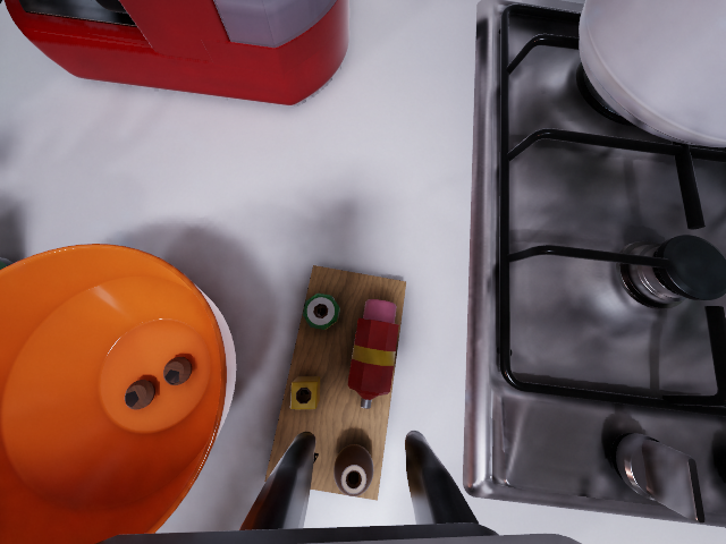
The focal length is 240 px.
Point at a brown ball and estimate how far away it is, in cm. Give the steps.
Location: (354, 478)
Edges: (333, 470), (373, 470)
Apparent size = 373 − 333 = 40 px
True size ≈ 2.4 cm
Depth = focal length × true size ÷ apparent size = 240 × 2.4 ÷ 40 = 14.4 cm
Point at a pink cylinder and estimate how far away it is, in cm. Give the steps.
Location: (386, 308)
Edges: (365, 308), (395, 312)
Apparent size = √((395 − 365)² + (312 − 308)²) = 30 px
True size ≈ 2.1 cm
Depth = focal length × true size ÷ apparent size = 240 × 2.1 ÷ 30 = 16.8 cm
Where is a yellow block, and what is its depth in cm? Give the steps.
Location: (310, 383)
Edges: (291, 393), (319, 393)
Apparent size = 319 − 291 = 28 px
True size ≈ 1.8 cm
Depth = focal length × true size ÷ apparent size = 240 × 1.8 ÷ 28 = 15.4 cm
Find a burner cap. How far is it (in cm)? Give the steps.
Location: (694, 282)
Edges: (689, 234), (689, 298)
Apparent size = 298 − 234 = 64 px
True size ≈ 4.8 cm
Depth = focal length × true size ÷ apparent size = 240 × 4.8 ÷ 64 = 18.0 cm
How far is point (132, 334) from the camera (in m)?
0.174
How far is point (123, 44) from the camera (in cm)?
18.7
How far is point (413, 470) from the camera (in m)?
0.095
